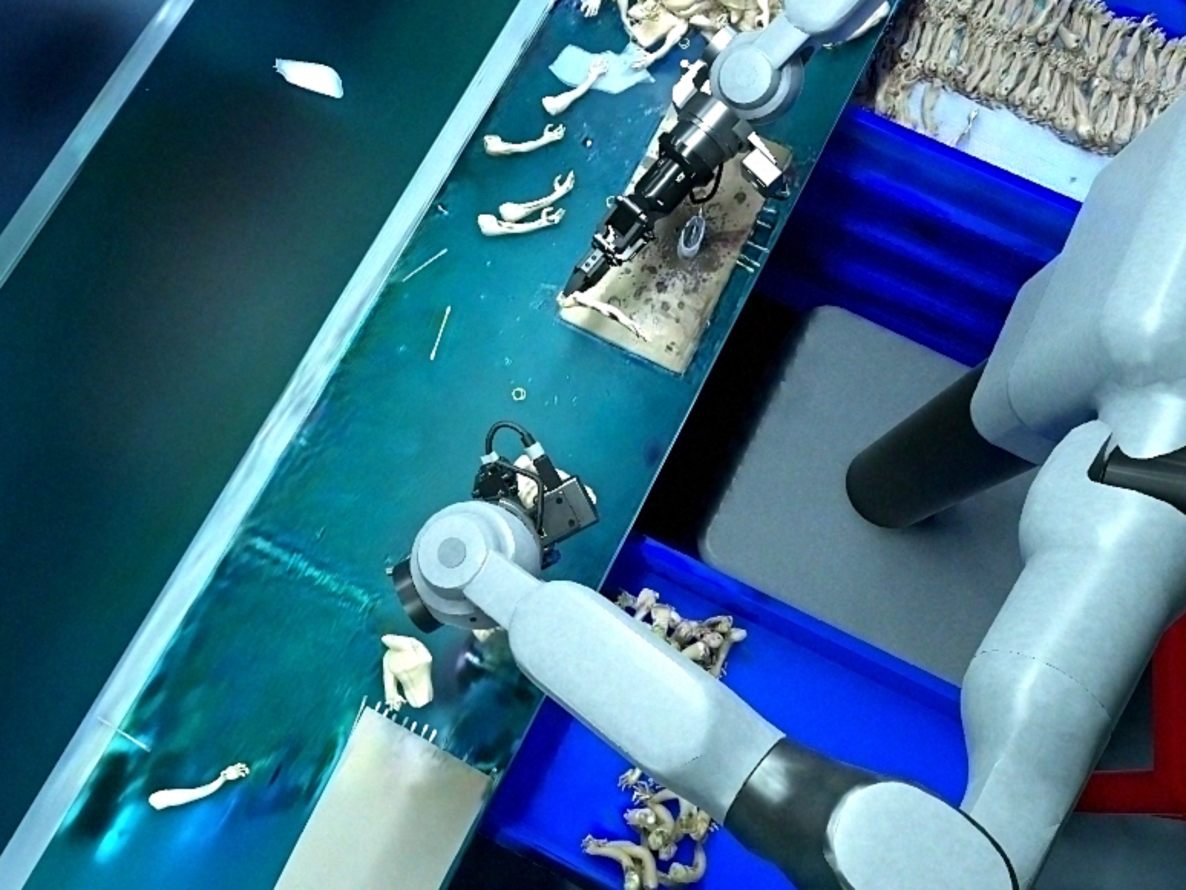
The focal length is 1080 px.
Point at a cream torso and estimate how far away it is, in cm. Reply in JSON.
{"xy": [416, 682], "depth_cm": 114.5}
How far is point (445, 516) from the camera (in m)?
0.786
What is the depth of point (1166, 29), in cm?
151.1
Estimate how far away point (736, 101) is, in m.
1.096
